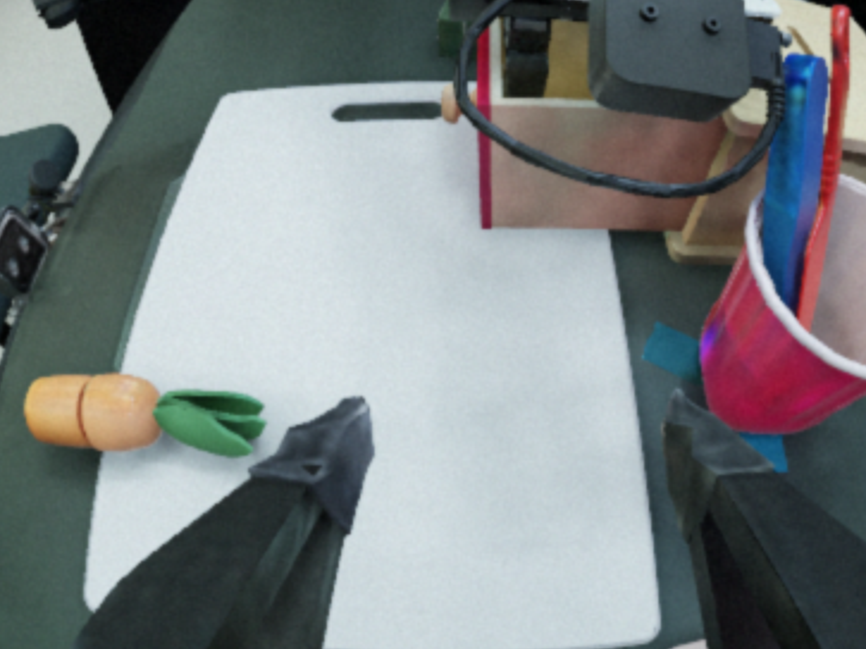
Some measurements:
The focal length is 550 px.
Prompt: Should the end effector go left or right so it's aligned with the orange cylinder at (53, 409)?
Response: left

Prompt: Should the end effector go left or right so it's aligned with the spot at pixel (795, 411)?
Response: right

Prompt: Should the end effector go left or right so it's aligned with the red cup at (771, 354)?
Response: right

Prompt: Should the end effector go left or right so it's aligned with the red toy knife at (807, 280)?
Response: right

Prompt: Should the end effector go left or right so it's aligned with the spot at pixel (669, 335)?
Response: right

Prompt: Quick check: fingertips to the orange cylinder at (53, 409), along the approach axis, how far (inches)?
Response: 1.6 in

